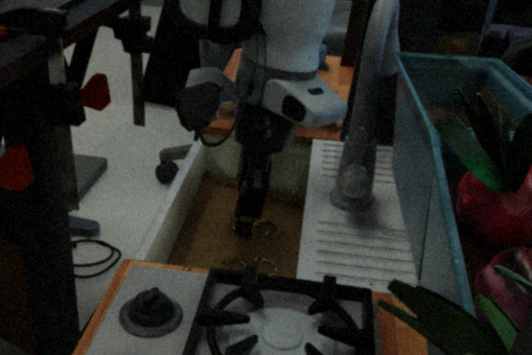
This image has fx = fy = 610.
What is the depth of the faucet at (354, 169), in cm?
62.0
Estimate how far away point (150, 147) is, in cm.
214.8
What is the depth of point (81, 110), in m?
0.715
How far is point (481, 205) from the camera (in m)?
0.321
